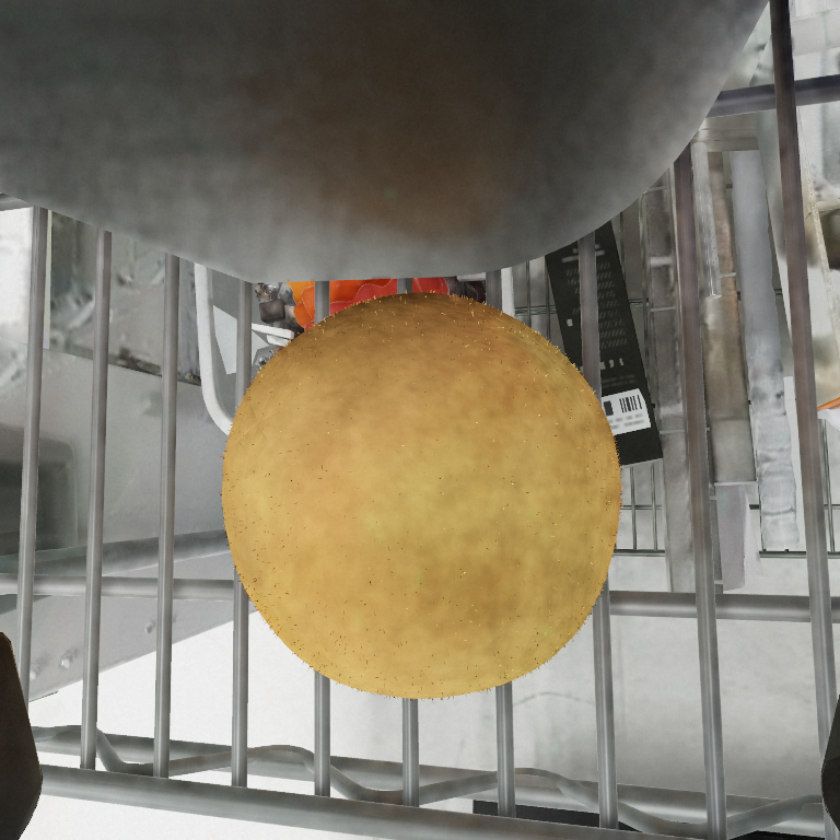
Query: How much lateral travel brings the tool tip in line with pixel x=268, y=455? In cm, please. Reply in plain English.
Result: The off-center distance of pixel x=268, y=455 from the gripper centerline is 2.1 cm to the left.
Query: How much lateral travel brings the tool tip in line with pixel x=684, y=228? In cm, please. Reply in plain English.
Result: The off-center distance of pixel x=684, y=228 from the gripper centerline is 5.2 cm to the right.
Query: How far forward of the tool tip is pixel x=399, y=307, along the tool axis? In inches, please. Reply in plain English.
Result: Along where the gripper points, the separation between its tips and pixel x=399, y=307 is 1.3 in.
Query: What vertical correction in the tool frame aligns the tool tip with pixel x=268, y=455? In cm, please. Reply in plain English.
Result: For the arm to point straight at pixel x=268, y=455, its up/down shift in the tool frame is 1.5 cm up.
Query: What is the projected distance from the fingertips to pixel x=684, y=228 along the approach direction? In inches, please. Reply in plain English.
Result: Along where the gripper points, the separation between its tips and pixel x=684, y=228 is 3.1 in.
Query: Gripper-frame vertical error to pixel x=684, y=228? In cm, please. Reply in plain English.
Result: In the end effector's frame, the vertical correction needed to align with pixel x=684, y=228 is 4.0 cm up.
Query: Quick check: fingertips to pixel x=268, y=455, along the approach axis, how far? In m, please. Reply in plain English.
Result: Along the tool axis, pixel x=268, y=455 sits beyond the tool tip by 0.018 m.
